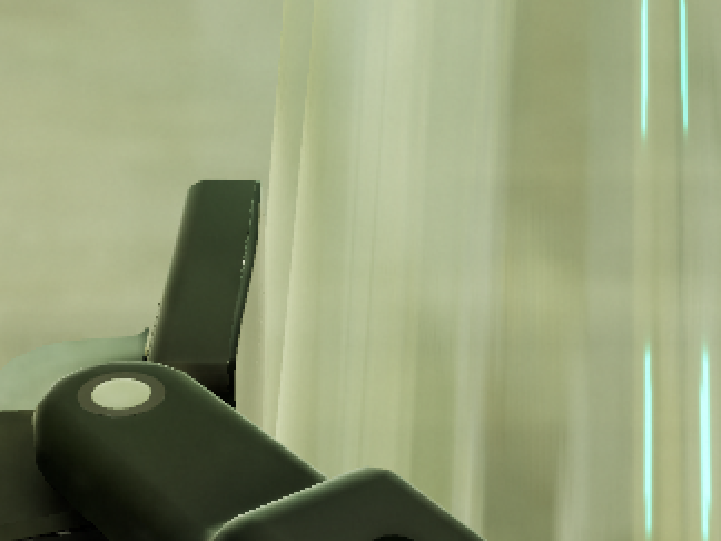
Which one is closer up, pixel (181, 154) or pixel (179, 366)?

pixel (179, 366)

Which one is closer up, pixel (359, 499) or pixel (30, 190)?

pixel (359, 499)

Check whether the distance from the camera to pixel (72, 65) exceeds 200 mm. Reply YES or NO.

YES

Work out how far pixel (181, 154) is from pixel (87, 10).

33 mm

what depth is pixel (199, 165) at

337 mm

